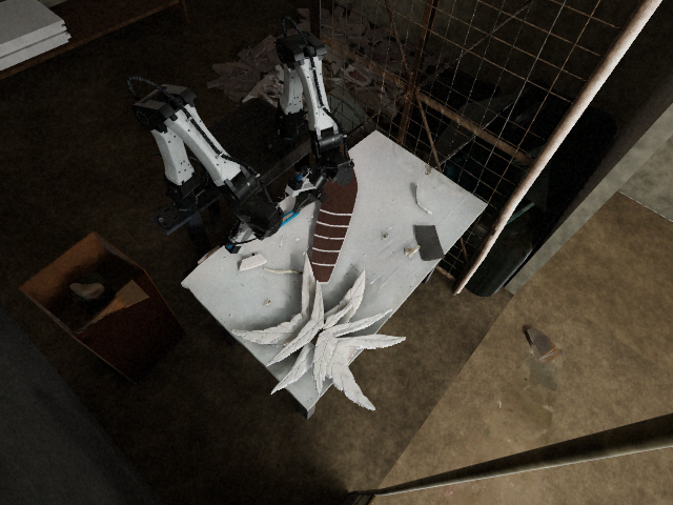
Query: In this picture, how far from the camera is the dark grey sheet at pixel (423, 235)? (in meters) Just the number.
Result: 1.265
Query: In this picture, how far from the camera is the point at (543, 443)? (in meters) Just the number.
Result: 1.674
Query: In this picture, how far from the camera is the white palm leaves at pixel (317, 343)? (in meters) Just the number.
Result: 1.018
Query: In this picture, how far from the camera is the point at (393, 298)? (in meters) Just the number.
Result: 1.150
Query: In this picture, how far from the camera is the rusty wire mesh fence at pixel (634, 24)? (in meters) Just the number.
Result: 0.800
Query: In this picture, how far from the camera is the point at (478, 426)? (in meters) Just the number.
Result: 1.691
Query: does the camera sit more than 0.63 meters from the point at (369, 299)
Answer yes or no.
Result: Yes
